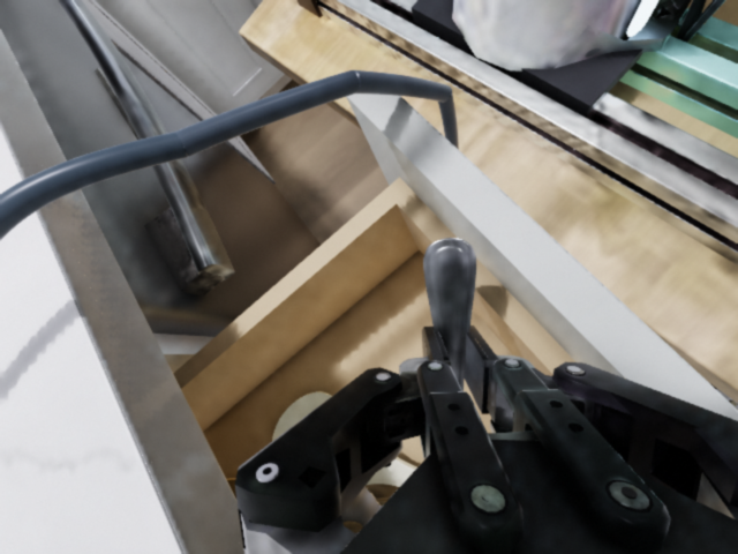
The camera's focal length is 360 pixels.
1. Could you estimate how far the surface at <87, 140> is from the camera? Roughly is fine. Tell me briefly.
Approximately 29 centimeters.
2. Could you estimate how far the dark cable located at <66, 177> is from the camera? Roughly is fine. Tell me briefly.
Approximately 11 centimeters.
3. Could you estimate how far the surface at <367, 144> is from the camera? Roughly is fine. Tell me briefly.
Approximately 117 centimeters.
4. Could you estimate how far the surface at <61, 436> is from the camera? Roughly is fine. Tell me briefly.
Approximately 13 centimeters.
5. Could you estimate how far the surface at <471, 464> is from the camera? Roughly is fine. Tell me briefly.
Approximately 7 centimeters.
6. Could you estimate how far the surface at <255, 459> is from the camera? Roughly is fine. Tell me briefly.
Approximately 8 centimeters.
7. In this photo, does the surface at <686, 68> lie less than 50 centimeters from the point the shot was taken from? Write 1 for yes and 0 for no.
1
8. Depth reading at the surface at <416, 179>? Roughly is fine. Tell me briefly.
Maybe 18 centimeters.
